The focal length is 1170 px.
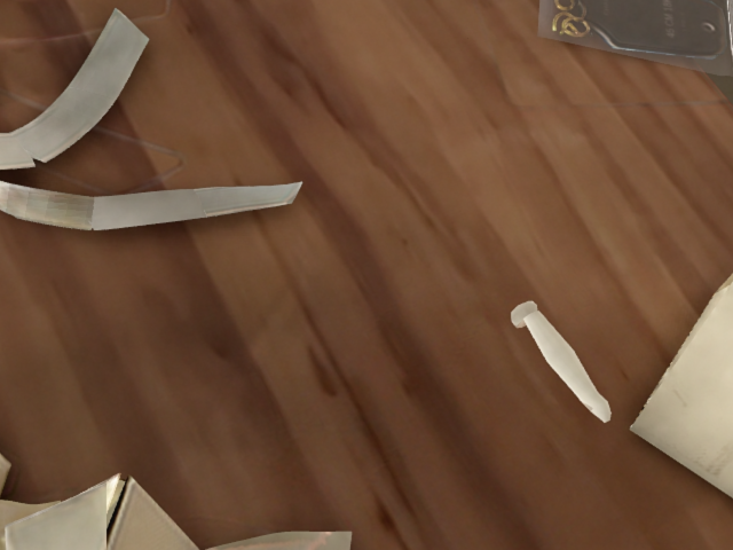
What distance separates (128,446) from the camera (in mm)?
372

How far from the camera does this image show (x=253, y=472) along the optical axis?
0.373 meters

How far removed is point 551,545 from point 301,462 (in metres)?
0.085

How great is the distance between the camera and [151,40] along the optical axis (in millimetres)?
471

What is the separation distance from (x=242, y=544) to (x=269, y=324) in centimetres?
10.7

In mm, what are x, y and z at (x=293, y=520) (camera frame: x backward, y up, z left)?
(-366, -77, 23)

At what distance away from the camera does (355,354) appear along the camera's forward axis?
404 millimetres

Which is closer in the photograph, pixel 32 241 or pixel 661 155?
pixel 32 241

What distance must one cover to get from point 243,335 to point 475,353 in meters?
0.082

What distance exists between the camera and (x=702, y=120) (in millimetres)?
497

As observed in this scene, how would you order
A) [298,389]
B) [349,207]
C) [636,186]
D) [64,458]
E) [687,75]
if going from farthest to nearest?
[687,75], [636,186], [349,207], [298,389], [64,458]

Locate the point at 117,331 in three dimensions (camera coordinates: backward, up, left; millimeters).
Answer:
(-394, -19, 84)

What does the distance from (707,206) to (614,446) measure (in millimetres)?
122

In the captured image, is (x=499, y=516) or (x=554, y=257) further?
(x=554, y=257)

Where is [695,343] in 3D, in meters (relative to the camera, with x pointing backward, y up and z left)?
(-0.384, -0.022, -0.109)

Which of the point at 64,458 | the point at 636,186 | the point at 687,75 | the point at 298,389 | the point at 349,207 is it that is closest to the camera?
the point at 64,458

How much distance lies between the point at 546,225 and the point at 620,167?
4.7cm

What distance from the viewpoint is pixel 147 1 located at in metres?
0.483

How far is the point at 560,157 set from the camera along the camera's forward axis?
47.2 centimetres

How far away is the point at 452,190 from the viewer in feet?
1.485

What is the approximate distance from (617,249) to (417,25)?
133mm

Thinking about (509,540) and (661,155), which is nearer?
(509,540)

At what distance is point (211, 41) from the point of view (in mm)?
476
